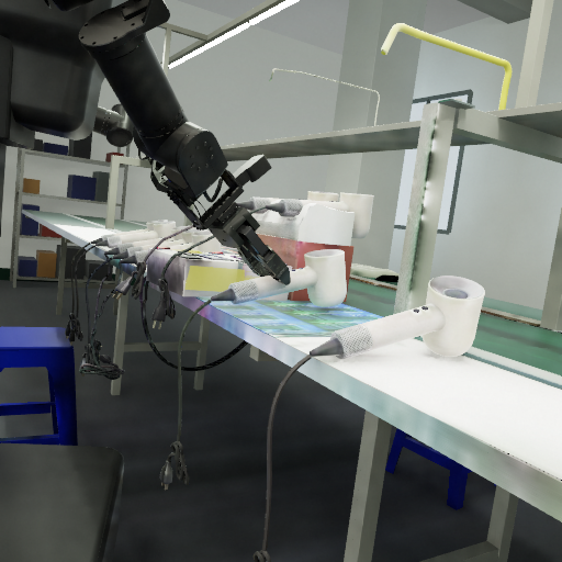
the grey metal post at (408, 300) camera depth - 98.4 cm.
distance from camera to point (59, 357) - 183.0 cm.
depth offset point (423, 521) relative to point (13, 34) - 92.8 cm.
point (96, 439) vs the white hair dryer at (458, 304) nearer camera - The white hair dryer at (458, 304).
point (396, 396) distance from viewpoint - 57.9 cm.
